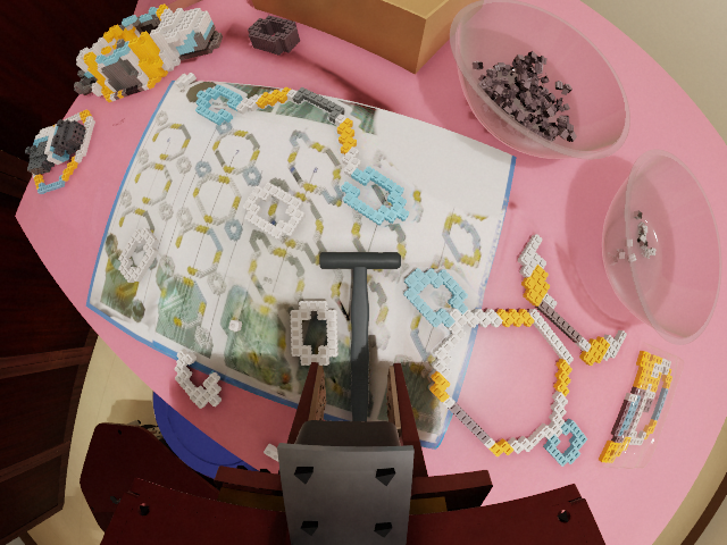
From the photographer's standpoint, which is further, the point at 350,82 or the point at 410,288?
the point at 350,82

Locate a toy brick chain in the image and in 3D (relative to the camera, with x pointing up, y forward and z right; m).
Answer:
(270, 99), at (0.127, 0.201, -0.068)

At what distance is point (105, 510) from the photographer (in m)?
0.51

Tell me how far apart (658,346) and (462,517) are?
10.60 inches

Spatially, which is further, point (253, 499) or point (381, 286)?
point (381, 286)

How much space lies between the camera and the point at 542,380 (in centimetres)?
19.1

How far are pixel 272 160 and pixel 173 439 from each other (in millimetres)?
584

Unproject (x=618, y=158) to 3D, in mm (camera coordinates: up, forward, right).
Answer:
(102, 205, 228)

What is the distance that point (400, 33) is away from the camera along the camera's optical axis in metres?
0.17

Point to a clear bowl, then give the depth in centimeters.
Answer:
(683, 281), 17.0 centimeters

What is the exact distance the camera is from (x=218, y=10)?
0.732ft

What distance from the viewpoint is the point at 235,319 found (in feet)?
0.65

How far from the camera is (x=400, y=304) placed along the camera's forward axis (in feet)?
0.64

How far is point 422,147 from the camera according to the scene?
204 millimetres

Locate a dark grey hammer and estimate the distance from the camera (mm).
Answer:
[332, 260], 187 mm

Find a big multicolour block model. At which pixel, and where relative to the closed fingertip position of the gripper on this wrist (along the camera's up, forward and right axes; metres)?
(159, 31), offset (0.257, 0.022, -0.168)

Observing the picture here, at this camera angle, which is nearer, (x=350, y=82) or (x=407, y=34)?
(x=407, y=34)

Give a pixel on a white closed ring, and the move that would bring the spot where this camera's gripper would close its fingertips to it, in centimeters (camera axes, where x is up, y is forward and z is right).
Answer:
(256, 220), offset (8.7, 4.4, -6.5)

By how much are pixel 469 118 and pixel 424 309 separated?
14.5 centimetres

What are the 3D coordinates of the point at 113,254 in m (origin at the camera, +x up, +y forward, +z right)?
(0.014, 0.201, -0.205)

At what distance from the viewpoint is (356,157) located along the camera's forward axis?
0.661 ft

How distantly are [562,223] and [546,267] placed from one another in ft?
0.12
